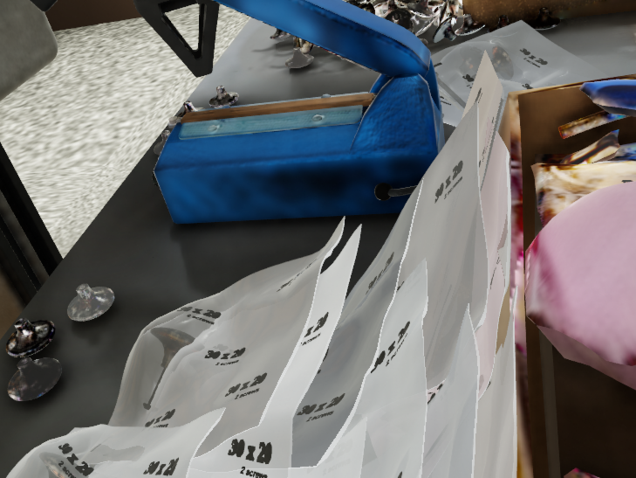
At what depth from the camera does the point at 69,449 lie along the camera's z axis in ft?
0.86

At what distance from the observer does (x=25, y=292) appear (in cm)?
80.7

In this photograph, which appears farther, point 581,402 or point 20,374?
point 20,374

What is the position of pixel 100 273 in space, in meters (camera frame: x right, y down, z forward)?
(-0.149, 0.023, 0.434)

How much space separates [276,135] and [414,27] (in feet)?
1.02

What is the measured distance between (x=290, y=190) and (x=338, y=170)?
3.6 cm

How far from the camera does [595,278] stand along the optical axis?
170mm

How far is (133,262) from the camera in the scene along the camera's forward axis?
0.44 meters

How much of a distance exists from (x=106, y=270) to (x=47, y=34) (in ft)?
1.26

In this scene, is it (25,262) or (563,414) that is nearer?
(563,414)

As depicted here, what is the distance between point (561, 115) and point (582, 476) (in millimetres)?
178

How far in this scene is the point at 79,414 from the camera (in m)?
0.33

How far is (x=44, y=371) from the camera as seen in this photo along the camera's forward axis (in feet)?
1.15

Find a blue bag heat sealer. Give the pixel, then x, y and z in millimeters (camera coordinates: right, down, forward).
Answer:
(224, 155), at (-61, -54, 418)

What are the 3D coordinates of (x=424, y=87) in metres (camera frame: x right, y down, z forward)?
(0.061, -0.087, 0.369)

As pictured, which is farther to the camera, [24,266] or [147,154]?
[24,266]

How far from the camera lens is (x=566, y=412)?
197 mm

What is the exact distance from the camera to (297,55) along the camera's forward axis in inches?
25.99
